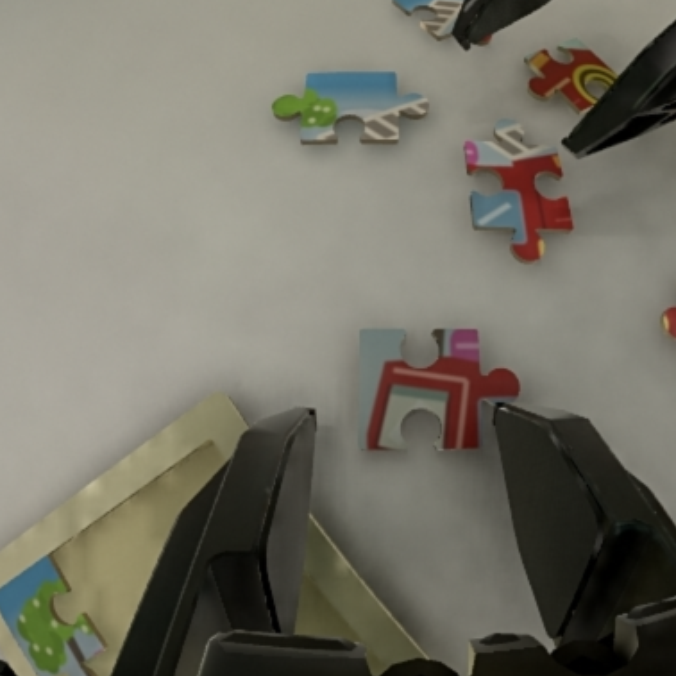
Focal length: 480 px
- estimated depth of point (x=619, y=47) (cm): 14.6
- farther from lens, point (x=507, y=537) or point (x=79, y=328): point (x=79, y=328)
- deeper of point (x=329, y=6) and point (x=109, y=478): point (x=329, y=6)
